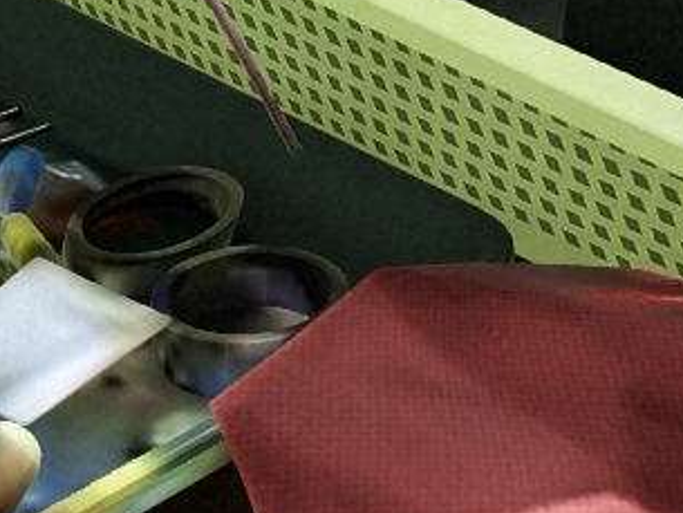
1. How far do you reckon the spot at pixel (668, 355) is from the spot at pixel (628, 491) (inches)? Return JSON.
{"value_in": 1.5}
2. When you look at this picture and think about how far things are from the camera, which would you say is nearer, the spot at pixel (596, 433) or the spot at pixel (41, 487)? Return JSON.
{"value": "spot at pixel (596, 433)"}
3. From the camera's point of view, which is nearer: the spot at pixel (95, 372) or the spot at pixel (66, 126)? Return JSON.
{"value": "spot at pixel (95, 372)"}
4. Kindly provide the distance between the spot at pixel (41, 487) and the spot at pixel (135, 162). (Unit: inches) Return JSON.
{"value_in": 5.1}
